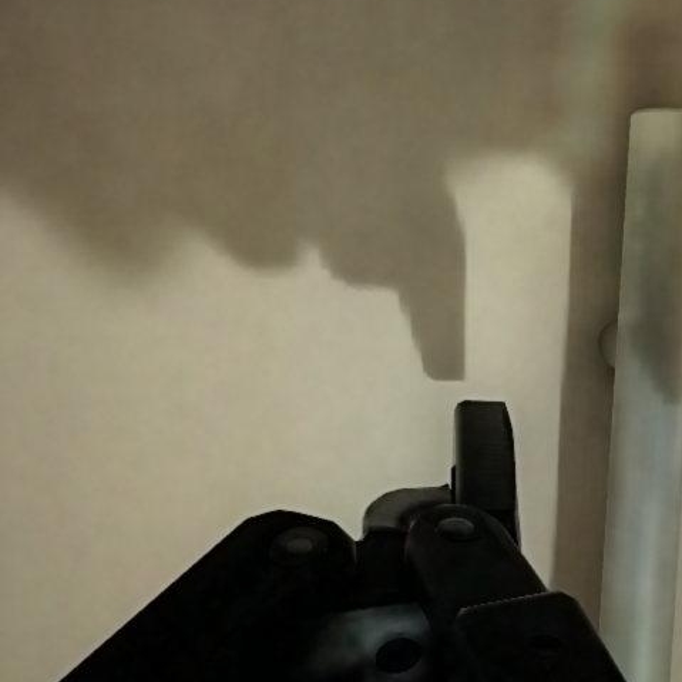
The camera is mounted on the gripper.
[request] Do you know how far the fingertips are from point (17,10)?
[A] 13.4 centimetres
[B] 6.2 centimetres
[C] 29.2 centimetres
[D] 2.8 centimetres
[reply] A
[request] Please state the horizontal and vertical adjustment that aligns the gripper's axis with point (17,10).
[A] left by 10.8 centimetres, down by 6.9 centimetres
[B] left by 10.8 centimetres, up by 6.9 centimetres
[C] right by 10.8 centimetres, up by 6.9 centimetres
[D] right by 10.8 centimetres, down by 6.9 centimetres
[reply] B
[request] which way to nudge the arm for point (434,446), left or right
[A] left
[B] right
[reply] A
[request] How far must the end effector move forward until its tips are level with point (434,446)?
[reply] 2.3 centimetres.
